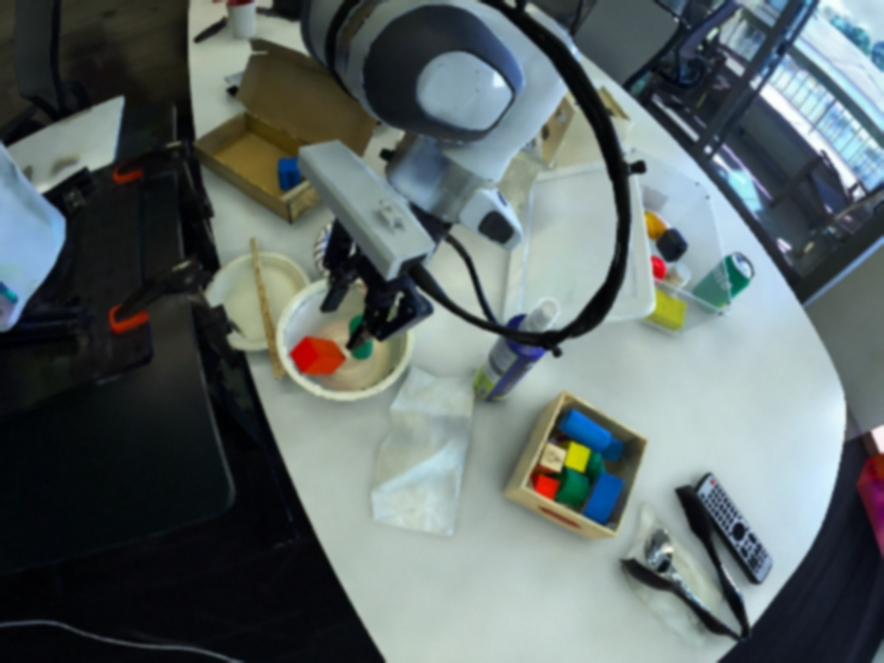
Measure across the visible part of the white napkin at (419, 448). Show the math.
Actual size ≈ 9.4 cm
Edge pixels: (383, 442), (464, 457)
Size in the image = √((464 - 383)² + (457 - 442)²) = 82 px
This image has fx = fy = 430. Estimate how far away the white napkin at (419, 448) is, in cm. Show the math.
Distance = focal length · actual size / size in the image = 430 · 9.4 / 82 = 49.3 cm
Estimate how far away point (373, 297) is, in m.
0.391
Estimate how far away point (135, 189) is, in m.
0.395
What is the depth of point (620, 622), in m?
0.411
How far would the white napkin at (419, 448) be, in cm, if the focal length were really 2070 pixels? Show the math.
Distance = focal length · actual size / size in the image = 2070 · 9.4 / 82 = 237.3 cm
